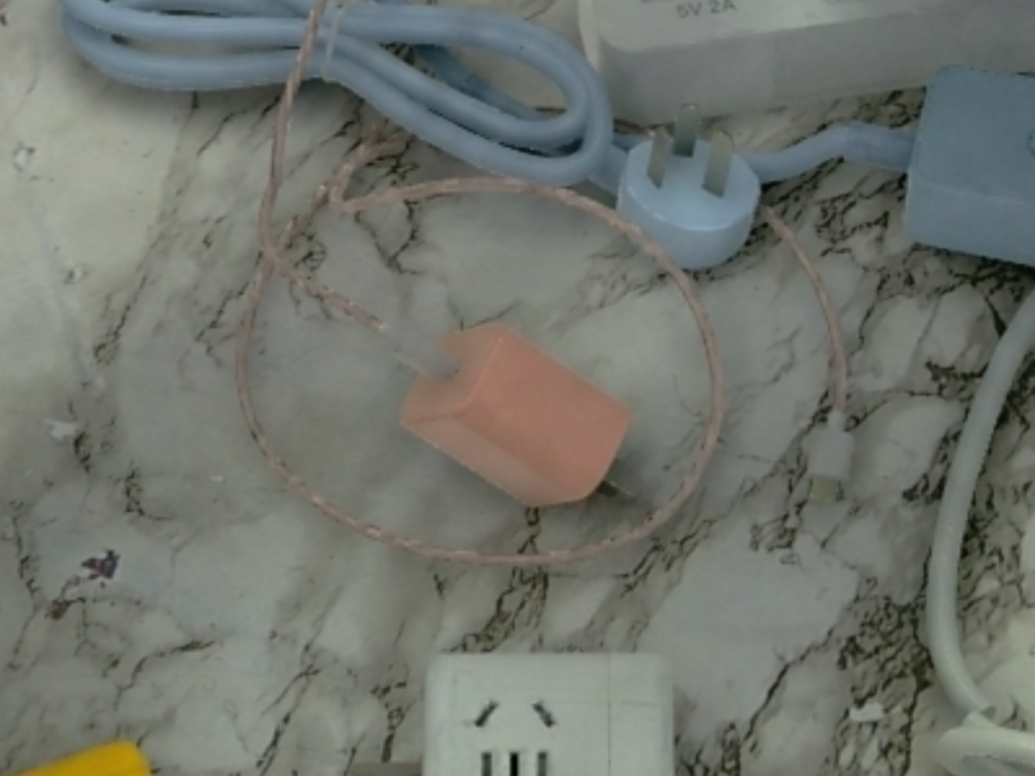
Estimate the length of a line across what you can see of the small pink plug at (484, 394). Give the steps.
Physical span: about 7.9 cm
Opposite edges: (380, 327), (637, 493)
Span in the image = sqrt((637 - 380)^2 + (493 - 327)^2) = 306 px
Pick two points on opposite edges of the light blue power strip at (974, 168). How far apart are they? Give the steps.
Physical span: about 4.9 cm
Opposite edges: (958, 250), (995, 69)
Span in the image = sqrt((995 - 958)^2 + (250 - 69)^2) = 185 px
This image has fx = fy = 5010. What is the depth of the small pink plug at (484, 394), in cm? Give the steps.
Depth = focal length * physical span / span in the image = 5010 * 7.9 / 306 = 129.3 cm
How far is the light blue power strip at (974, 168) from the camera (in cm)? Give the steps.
Depth = focal length * physical span / span in the image = 5010 * 4.9 / 185 = 132.7 cm
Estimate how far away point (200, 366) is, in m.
1.32
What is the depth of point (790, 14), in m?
1.35
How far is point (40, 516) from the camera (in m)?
1.28
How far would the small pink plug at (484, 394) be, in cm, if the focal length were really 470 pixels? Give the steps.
Depth = focal length * physical span / span in the image = 470 * 7.9 / 306 = 12.1 cm
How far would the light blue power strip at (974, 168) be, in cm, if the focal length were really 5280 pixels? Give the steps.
Depth = focal length * physical span / span in the image = 5280 * 4.9 / 185 = 139.8 cm
